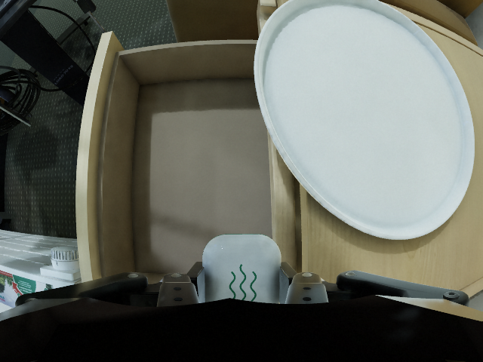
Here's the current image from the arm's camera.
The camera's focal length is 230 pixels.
| the white plate at column 410, row 145 z distance from camera | 7.0 inches. |
| tool-frame up/down offset to the white plate at column 410, row 145 | Up 3.8 inches. |
| the white plate at column 410, row 145 side relative to gripper (left/right) | Right. |
